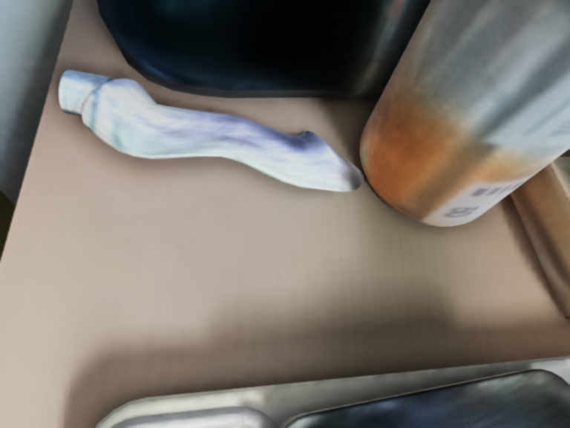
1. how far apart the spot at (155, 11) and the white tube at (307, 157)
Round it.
~6cm
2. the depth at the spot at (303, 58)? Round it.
~14cm
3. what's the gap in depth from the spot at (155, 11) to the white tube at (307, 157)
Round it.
~2cm
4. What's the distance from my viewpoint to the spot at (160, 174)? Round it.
~14cm
